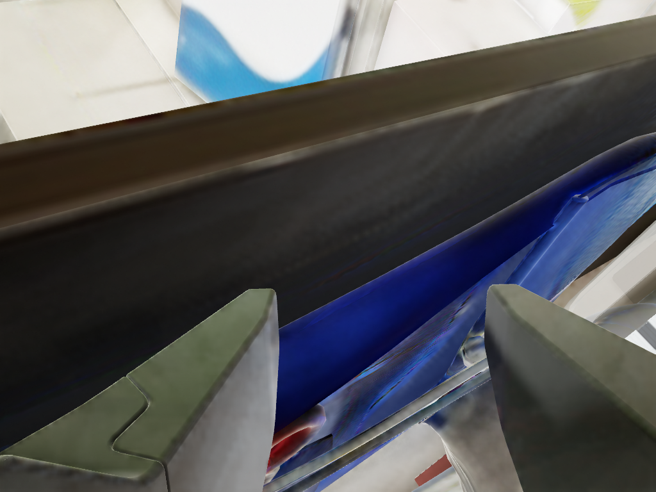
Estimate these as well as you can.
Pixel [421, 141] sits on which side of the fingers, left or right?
Right.

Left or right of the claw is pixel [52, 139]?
Left.

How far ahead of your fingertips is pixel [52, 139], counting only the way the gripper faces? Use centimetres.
Around 1.6 cm.

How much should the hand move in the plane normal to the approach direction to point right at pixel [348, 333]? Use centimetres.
Left by 0.4 cm, down by 3.0 cm.

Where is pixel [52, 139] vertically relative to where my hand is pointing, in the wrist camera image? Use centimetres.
Up by 2.4 cm.

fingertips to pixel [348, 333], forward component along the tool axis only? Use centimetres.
Around 4.8 cm.

